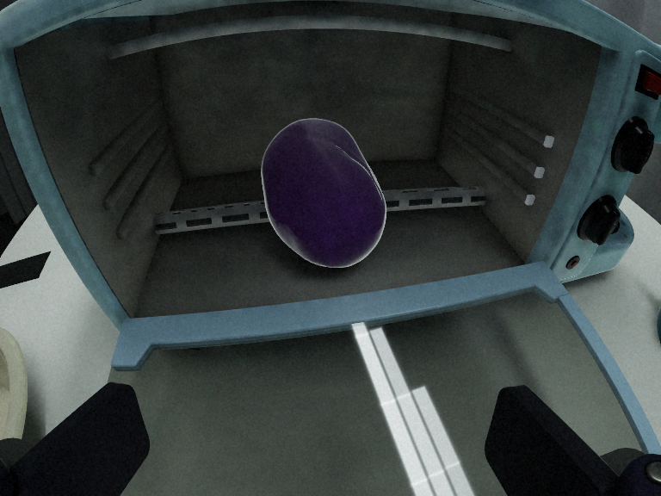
dist the surface at [416, 226] to the surface at [571, 312]:
11.9cm
closer: the surface at [24, 332] or the surface at [571, 312]:
the surface at [571, 312]
the surface at [480, 151] ↔ the surface at [556, 220] distance:
9.1cm
